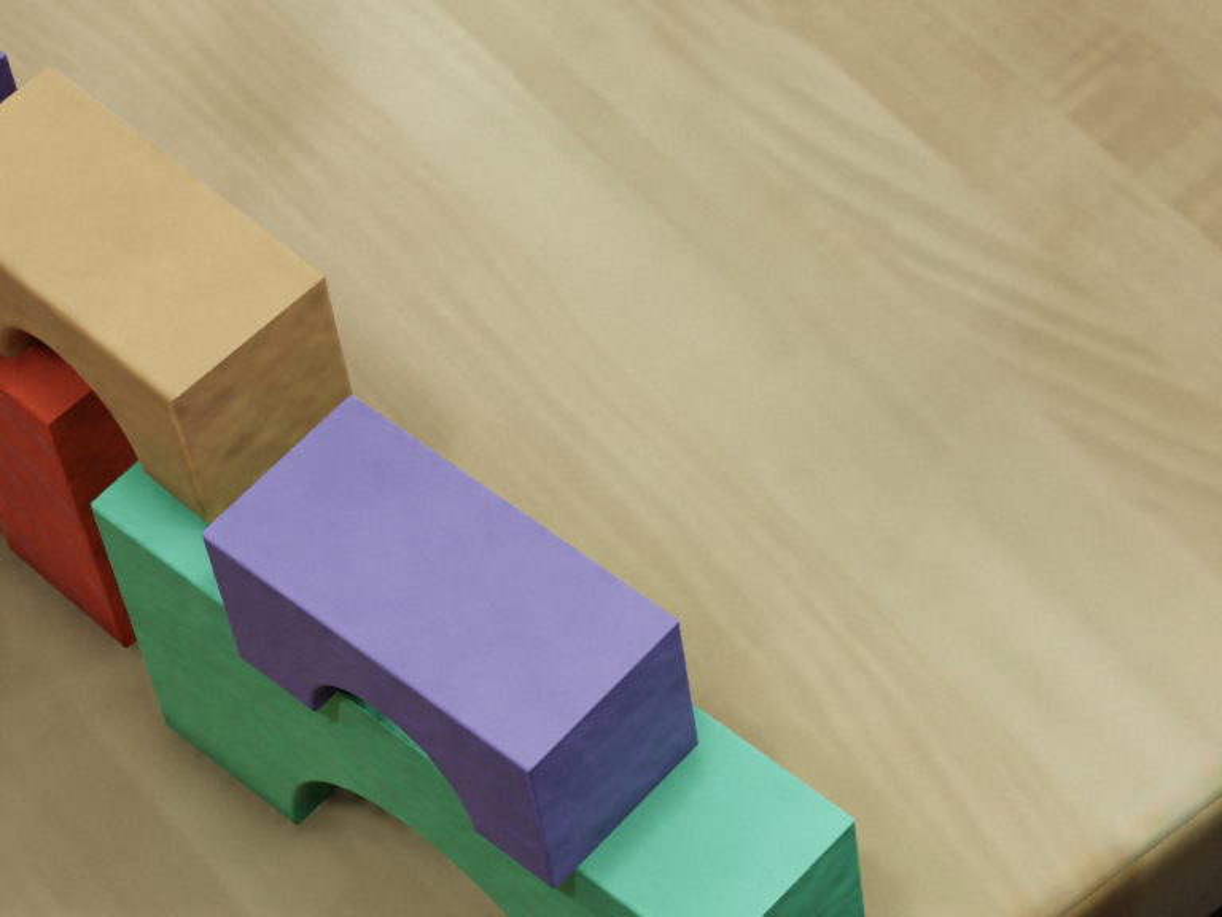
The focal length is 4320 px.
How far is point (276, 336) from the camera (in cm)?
74.5
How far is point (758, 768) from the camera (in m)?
0.72
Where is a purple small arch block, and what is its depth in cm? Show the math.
Position in the image: (468, 626)
Endpoints: (252, 485), (656, 785)
Size in pixels = √((656 - 252)² + (785 - 485)²) = 503 px
True size ≈ 8.4 cm
Depth = focal length × true size / size in pixels = 4320 × 8.4 / 503 = 72.1 cm
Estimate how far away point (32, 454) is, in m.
0.80
